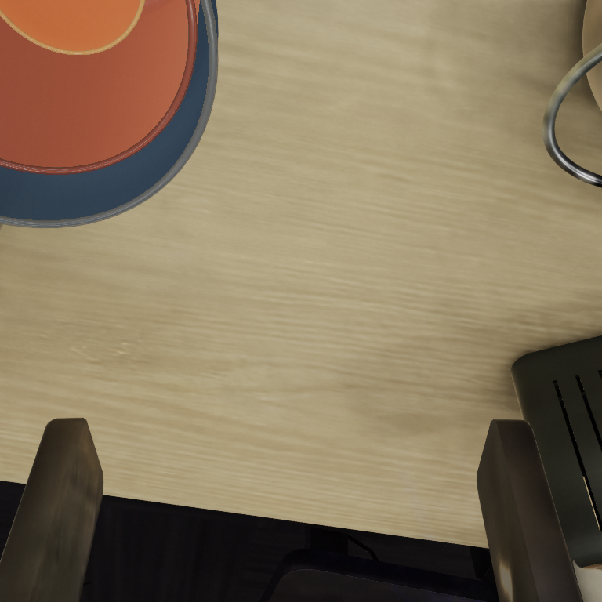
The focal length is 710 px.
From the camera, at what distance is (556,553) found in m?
0.10

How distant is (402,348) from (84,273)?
0.15 meters

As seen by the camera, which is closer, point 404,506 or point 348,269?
point 348,269

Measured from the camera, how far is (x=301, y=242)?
30.9cm

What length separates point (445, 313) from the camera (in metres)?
0.33

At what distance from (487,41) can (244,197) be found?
110 mm

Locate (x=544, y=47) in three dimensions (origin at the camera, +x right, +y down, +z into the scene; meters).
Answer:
(0.085, -0.089, 0.250)

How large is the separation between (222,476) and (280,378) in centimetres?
9.4

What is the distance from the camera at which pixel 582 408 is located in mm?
311

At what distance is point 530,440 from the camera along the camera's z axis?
119 millimetres

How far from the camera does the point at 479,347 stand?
34.7cm

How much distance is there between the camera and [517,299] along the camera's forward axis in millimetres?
325

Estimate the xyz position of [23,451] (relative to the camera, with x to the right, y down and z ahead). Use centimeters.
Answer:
(-16.1, 8.8, 41.5)

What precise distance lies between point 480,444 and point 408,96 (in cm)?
21.1

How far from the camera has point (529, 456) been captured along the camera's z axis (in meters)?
0.12

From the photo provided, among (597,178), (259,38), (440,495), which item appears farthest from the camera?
(440,495)

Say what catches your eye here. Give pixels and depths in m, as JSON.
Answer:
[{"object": "metal container", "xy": [590, 24], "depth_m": 0.224}]

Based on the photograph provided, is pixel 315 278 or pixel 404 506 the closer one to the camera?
pixel 315 278
